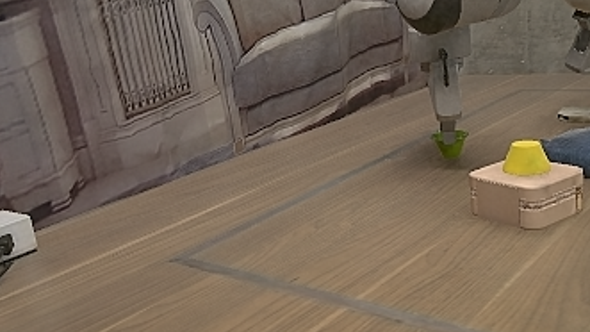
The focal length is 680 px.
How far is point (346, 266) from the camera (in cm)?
69.8
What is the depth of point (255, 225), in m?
0.854
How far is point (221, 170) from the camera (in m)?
1.146
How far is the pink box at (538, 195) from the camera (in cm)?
73.5
